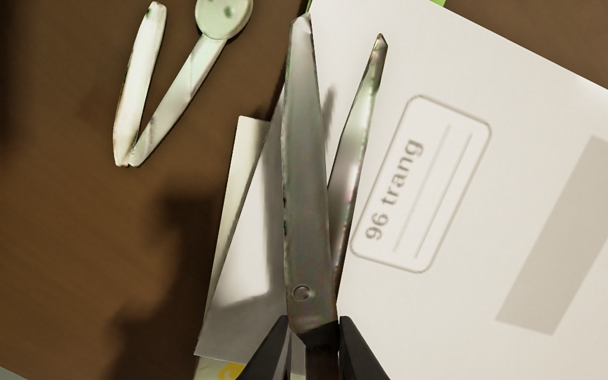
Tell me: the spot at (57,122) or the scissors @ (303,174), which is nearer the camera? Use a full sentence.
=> Measured from the camera, the closer of the spot at (57,122) and the scissors @ (303,174) is the scissors @ (303,174).
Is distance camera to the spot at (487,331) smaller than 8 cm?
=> no
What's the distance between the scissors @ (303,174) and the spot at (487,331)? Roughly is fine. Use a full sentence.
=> The direct distance between the scissors @ (303,174) and the spot at (487,331) works out to 13 cm.
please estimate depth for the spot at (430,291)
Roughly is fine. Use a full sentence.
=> The spot at (430,291) appears at a camera distance of 14 cm.
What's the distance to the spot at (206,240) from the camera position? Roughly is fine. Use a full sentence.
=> The depth at the spot at (206,240) is 17 cm.
